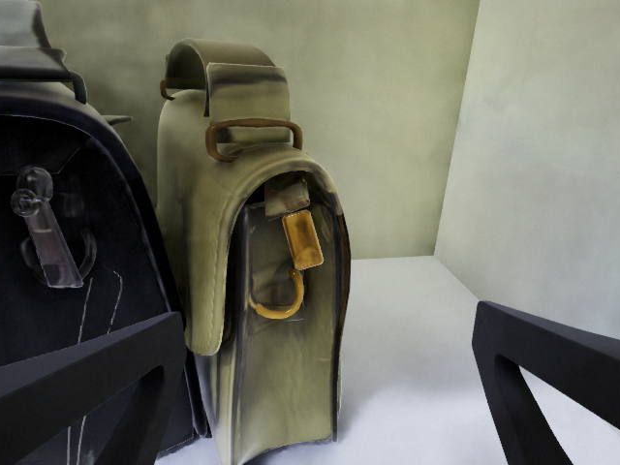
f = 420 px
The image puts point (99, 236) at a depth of 15.2 cm.
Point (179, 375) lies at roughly 11.0 cm from the camera.
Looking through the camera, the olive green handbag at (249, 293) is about 15.0 cm away.
